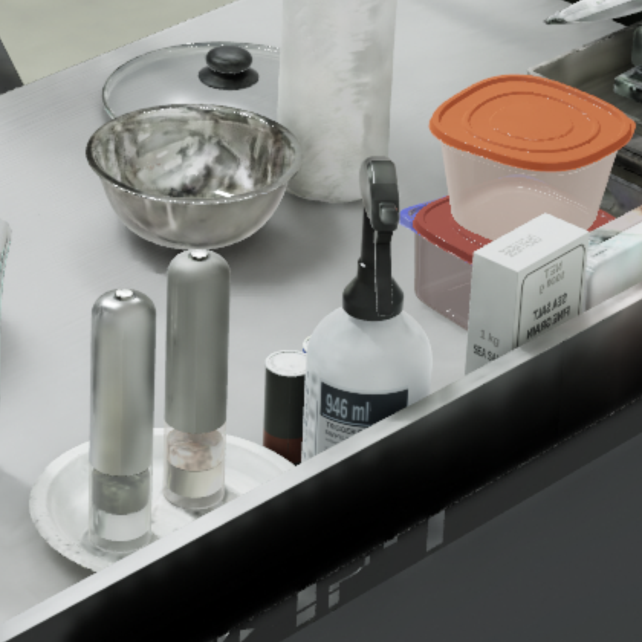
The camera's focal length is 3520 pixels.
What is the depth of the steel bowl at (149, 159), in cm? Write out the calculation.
Actual size: about 17.5 cm
Opposite edges: (99, 177), (293, 177)
Size in pixels = 293 - 99 = 194 px
Depth = focal length * actual size / size in pixels = 3520 * 17.5 / 194 = 317.5 cm
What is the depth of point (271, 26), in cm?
364.2
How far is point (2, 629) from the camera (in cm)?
249.0
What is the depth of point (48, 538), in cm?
273.8
